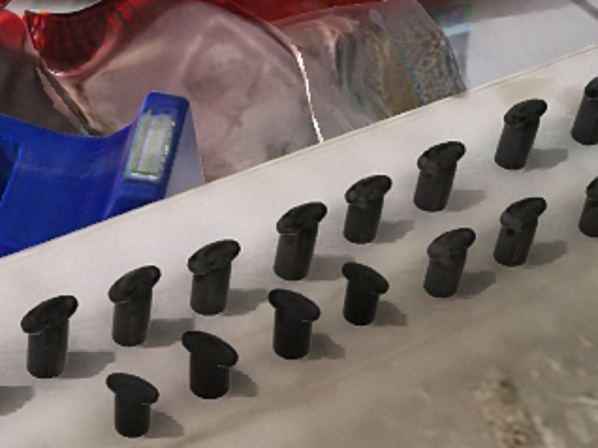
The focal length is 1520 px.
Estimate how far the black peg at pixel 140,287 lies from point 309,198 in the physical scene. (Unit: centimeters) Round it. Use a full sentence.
From point 309,198 to the black peg at pixel 140,287 it is 8 cm.
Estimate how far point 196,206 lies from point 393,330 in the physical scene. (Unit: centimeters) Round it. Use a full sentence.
From point 393,330 to point 196,206 it is 7 cm.
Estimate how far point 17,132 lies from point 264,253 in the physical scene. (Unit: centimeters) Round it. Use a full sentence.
From point 264,253 to point 17,132 it is 13 cm.
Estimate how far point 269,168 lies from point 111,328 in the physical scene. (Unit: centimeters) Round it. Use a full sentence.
From point 111,328 to point 269,168 it is 8 cm.
